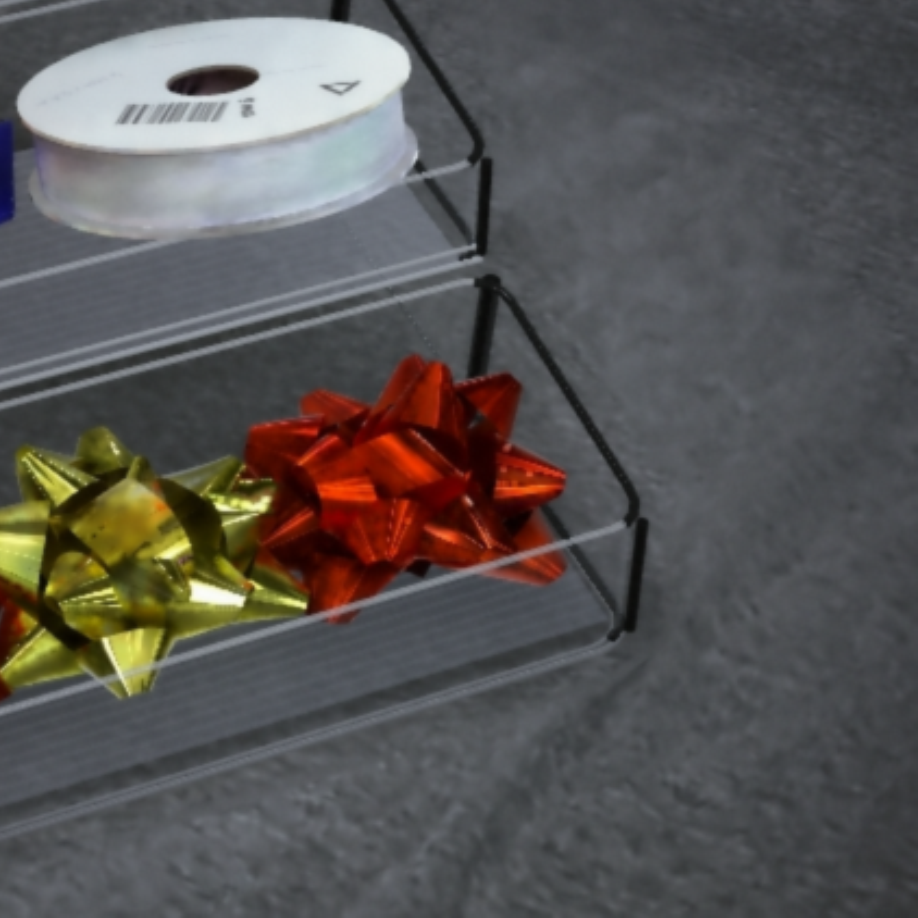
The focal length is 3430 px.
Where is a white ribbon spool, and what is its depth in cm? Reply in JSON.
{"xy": [264, 164], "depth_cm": 68.1}
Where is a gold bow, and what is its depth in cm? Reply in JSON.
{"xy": [157, 553], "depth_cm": 66.3}
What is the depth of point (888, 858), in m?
0.67
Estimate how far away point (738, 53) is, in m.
0.85
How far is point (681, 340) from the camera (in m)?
0.77
